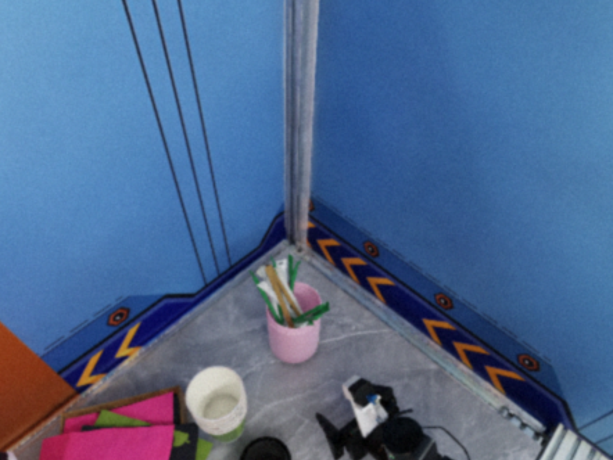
Find the depth of the pink napkin located at [161, 405].

Depth: 78.5 cm.

Need the camera-distance difference: the pink straw holder cup located at [291, 344] minus the spot at pixel [486, 38].

The pink straw holder cup located at [291, 344] is farther by 28.0 cm.

The spot at pixel [7, 78] and the spot at pixel [199, 151]: which of them is farther from the lens?

It would be the spot at pixel [199, 151].

How far is it from the pink napkin located at [161, 405] over to the pink straw holder cup located at [291, 344]?

Best guess: 25.8 cm.

